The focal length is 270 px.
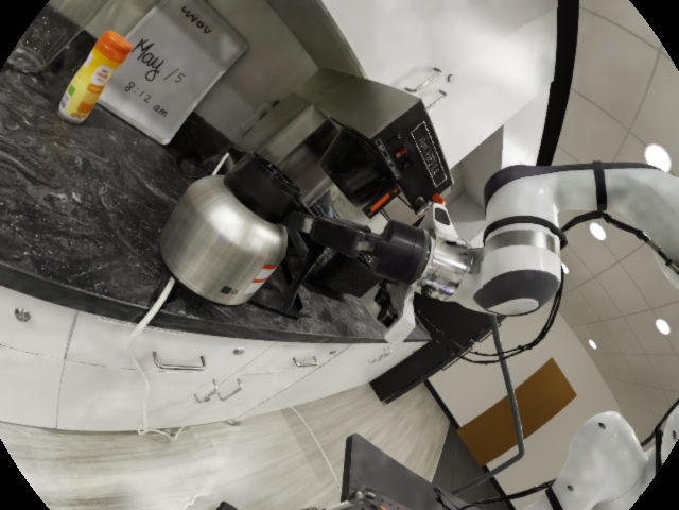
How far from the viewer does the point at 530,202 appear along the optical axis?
0.233 meters

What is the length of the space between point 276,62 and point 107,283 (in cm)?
71.8

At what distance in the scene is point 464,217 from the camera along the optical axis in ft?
5.746

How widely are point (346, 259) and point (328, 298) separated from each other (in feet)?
0.562

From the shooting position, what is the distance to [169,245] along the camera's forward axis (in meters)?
0.272

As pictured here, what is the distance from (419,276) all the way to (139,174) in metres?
0.520

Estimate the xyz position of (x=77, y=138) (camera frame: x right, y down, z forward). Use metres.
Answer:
(-0.454, -0.202, 0.268)

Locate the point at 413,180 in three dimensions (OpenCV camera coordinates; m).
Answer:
(0.131, -0.133, 0.447)

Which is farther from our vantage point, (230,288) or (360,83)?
(360,83)

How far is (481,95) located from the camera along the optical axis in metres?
0.655

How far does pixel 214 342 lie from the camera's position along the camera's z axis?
41.0 cm

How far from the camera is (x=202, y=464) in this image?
73.4 cm

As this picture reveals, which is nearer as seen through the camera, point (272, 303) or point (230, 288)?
point (230, 288)

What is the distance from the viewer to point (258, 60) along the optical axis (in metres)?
0.588

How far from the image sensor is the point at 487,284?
0.833 feet

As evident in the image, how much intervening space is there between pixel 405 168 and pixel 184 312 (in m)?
0.404

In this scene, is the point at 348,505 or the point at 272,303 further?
the point at 272,303
